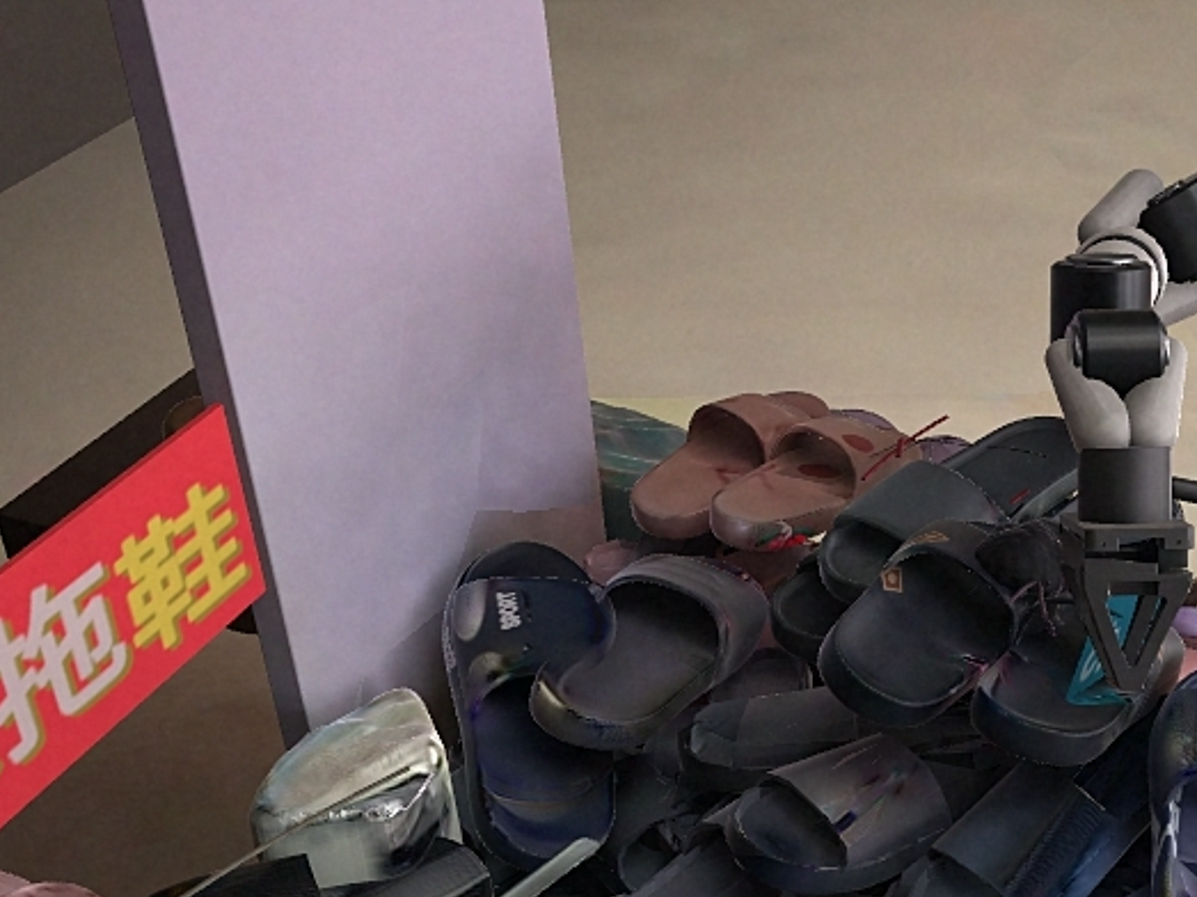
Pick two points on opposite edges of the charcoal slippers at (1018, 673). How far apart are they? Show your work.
Real size ≈ 20.5 cm
Edges: (869, 585), (1120, 734)
Size in the image = √((1120 - 869)² + (734 - 585)²) = 292 px
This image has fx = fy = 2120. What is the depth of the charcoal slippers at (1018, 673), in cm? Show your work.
Distance = focal length · real size / size in the image = 2120 · 20.5 / 292 = 148.8 cm
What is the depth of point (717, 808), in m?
1.532
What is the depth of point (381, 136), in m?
1.450
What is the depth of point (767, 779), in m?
1.427
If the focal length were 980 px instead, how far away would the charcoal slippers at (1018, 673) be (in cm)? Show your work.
Distance = focal length · real size / size in the image = 980 · 20.5 / 292 = 68.8 cm
